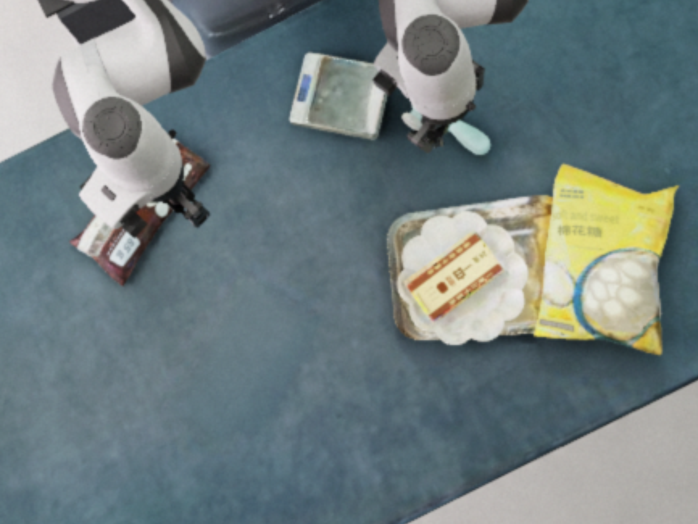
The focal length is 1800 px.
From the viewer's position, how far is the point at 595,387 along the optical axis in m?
2.401

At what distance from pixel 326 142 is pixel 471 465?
494mm

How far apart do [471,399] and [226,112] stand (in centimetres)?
53.7

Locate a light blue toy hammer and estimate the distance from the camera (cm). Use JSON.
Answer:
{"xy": [476, 142], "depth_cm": 246.1}

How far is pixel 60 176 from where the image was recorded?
255.7 centimetres

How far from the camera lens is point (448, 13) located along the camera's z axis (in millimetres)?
2177

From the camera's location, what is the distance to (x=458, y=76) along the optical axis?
2150 mm

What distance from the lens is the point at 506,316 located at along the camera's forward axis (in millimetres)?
2408

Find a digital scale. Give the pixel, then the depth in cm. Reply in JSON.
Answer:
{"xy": [337, 97], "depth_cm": 251.1}

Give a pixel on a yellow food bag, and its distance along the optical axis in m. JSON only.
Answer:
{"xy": [587, 300], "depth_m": 2.367}

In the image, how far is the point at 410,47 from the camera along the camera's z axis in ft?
6.962

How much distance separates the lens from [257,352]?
2469 mm

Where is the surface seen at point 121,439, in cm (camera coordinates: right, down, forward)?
(-31.2, 24.3, 246.7)

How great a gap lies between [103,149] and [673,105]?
83.7 centimetres

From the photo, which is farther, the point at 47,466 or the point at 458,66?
the point at 47,466

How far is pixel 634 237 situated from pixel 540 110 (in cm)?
23.6

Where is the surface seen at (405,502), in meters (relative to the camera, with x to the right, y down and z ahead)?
(0.075, 0.321, 2.401)

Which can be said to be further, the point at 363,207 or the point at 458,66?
the point at 363,207

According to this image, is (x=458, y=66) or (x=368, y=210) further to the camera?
(x=368, y=210)

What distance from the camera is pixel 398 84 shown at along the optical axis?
7.448 feet
